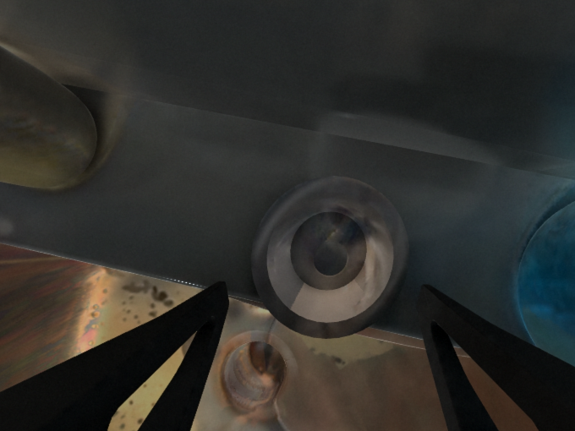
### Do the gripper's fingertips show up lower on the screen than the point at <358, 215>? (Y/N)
Y.

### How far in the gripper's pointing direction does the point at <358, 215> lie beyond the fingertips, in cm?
2.3 centimeters.

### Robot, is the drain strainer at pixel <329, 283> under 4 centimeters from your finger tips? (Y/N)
Y.

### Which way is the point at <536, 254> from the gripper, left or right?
Right.

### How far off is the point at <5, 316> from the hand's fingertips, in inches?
11.8 inches.

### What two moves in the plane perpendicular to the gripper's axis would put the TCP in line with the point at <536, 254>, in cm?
Right by 10.1 centimeters, up by 1.1 centimeters.

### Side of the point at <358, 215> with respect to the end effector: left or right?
Right.

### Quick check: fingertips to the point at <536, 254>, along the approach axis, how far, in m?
0.016 meters.

